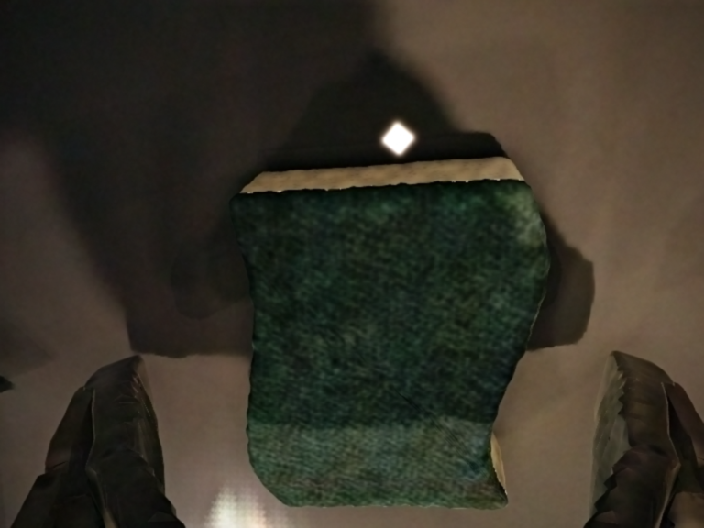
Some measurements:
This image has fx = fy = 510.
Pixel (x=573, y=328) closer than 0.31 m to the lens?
yes

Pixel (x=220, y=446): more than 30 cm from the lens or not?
no

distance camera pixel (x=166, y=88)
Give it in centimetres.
Roughly 13.0 cm.

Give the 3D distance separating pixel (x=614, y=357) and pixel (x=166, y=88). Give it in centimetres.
Looks like 13.2 cm.

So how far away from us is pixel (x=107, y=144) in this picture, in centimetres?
It's about 13.6 cm away.

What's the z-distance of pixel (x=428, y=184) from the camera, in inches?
Its depth is about 4.6 in.

